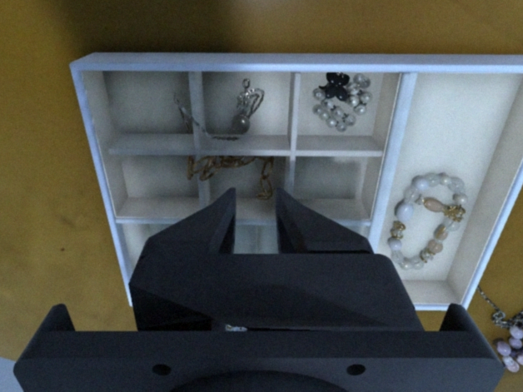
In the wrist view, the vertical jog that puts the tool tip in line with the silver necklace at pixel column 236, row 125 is 3 cm up.
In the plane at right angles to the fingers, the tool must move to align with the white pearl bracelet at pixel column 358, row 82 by 5 cm right and 6 cm up.
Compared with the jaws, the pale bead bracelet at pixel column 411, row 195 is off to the right.
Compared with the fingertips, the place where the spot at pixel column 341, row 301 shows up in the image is lower.
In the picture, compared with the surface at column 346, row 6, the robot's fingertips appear lower.
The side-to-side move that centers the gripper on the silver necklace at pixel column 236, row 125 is 1 cm left.
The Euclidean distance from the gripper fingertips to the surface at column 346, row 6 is 10 cm.
